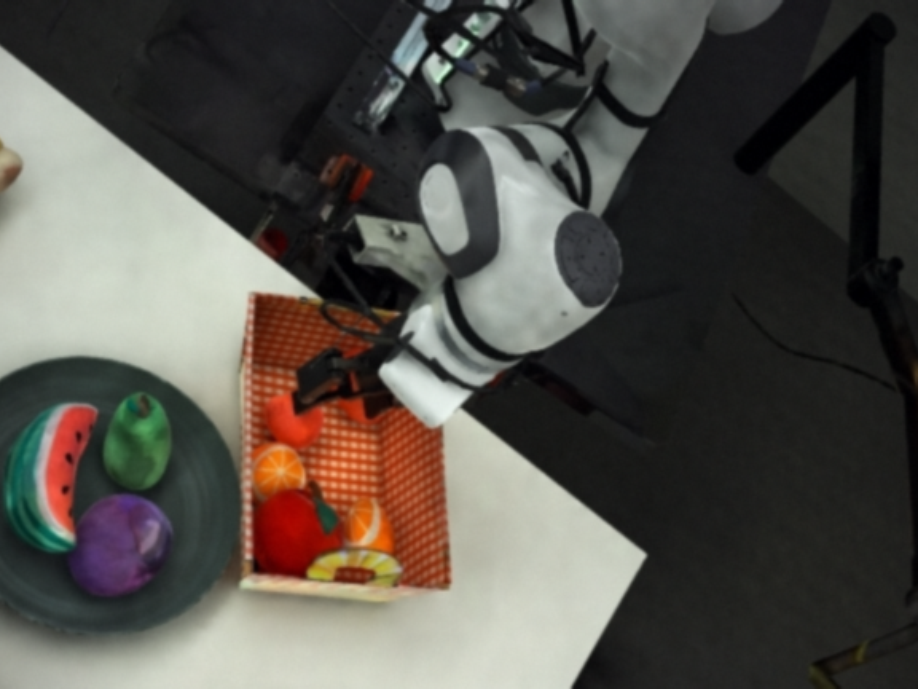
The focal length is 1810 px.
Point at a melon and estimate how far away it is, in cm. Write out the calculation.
Position in the image: (27, 503)
Opposite edges: (33, 547), (56, 405)
Size in pixels = sqrt((56 - 33)**2 + (547 - 405)**2) = 144 px
Actual size ~ 12.0 cm
Depth = focal length * actual size / size in pixels = 1810 * 12.0 / 144 = 150.8 cm
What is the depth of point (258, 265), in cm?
171.6
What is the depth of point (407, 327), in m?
1.422
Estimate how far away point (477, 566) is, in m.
1.669
